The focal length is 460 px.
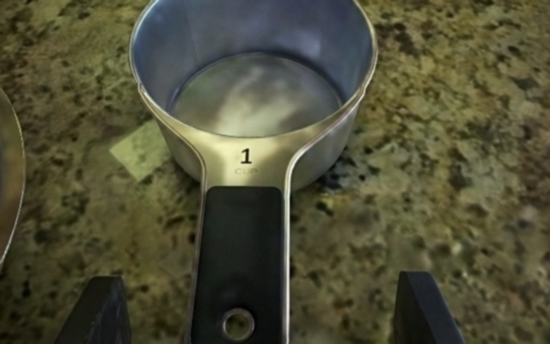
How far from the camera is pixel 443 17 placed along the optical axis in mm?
236

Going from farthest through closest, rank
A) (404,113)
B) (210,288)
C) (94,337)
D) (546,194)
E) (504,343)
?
(404,113), (546,194), (504,343), (210,288), (94,337)

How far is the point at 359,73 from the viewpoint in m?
0.180

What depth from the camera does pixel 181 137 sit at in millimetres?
141

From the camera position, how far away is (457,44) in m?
0.226

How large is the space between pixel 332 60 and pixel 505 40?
0.093 metres

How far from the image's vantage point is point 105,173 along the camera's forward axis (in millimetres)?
189

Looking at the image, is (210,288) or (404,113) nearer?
(210,288)

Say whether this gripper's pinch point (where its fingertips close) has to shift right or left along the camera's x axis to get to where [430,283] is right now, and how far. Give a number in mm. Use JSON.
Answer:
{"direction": "right", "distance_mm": 36}

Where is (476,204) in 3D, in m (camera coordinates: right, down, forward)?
(0.079, 0.013, 0.182)

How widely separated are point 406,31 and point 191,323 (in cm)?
18.2

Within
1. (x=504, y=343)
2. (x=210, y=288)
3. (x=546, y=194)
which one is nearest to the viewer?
(x=210, y=288)

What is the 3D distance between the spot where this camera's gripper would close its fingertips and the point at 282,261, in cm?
0.9

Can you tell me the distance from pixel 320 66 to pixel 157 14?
7.6 cm

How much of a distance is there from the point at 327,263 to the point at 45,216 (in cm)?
11.0

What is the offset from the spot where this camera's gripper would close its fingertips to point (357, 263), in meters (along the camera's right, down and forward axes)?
(0.033, 0.004, 0.055)

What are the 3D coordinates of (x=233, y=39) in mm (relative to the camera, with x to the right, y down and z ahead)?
(-19, -61, 213)

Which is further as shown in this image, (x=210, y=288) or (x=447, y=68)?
(x=447, y=68)

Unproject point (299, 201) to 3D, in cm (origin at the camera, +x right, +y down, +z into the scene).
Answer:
(1.0, 1.2, 18.3)

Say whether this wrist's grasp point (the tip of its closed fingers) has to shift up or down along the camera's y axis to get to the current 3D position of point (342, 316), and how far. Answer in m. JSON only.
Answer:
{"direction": "down", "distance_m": 0.020}

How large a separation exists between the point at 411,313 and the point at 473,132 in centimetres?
12.6

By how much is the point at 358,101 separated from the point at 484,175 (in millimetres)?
75

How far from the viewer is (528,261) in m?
0.170

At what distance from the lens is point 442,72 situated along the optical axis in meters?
0.217

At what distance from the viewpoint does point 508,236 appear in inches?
6.89

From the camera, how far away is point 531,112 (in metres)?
0.205

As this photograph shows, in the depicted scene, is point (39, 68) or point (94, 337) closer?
point (94, 337)
